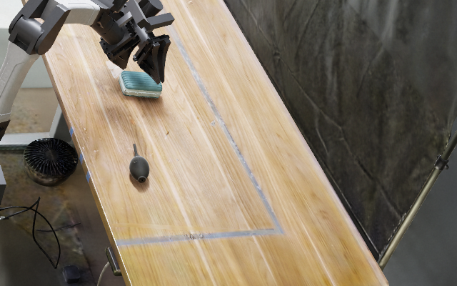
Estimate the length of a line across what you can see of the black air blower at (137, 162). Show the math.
Actual span ≈ 5.0 cm
Edge pixels: (129, 169), (145, 158)
Apparent span = √((145 − 129)² + (169 − 158)²) = 19 px
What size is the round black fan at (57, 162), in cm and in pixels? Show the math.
Actual span ≈ 21.0 cm
Edge pixels: (22, 162), (77, 162)
Apparent span = 77 − 22 = 55 px
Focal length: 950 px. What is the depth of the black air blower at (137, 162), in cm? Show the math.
Depth = focal length × actual span / apparent span = 950 × 5.0 / 19 = 250.0 cm
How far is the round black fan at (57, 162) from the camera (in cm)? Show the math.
Depth = focal length × actual span / apparent span = 950 × 21.0 / 55 = 362.7 cm
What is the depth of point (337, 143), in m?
2.85
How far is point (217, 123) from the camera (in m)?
2.82
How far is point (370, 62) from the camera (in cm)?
271.7
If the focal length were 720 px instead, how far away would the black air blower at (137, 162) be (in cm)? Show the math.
Depth = focal length × actual span / apparent span = 720 × 5.0 / 19 = 189.5 cm
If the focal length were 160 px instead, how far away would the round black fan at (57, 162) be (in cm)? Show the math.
Depth = focal length × actual span / apparent span = 160 × 21.0 / 55 = 61.1 cm
